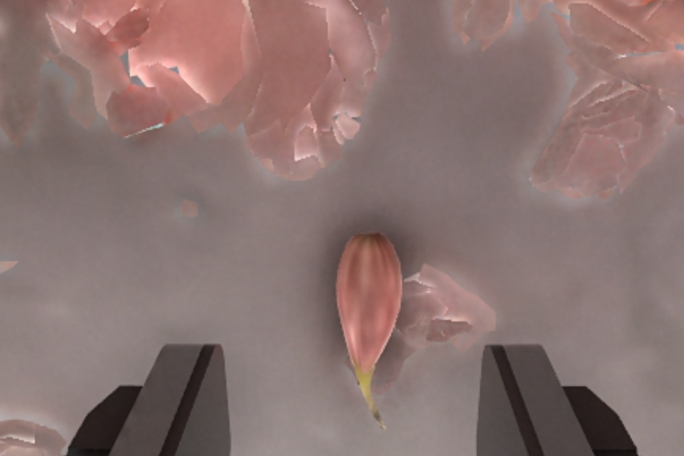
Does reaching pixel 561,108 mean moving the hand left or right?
Right
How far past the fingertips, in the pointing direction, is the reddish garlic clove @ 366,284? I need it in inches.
1.2 inches
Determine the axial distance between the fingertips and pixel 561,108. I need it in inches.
1.7 inches
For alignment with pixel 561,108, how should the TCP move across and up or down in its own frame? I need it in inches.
Right 1.4 inches and up 1.2 inches
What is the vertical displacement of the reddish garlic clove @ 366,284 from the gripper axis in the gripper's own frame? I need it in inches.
Up 0.1 inches
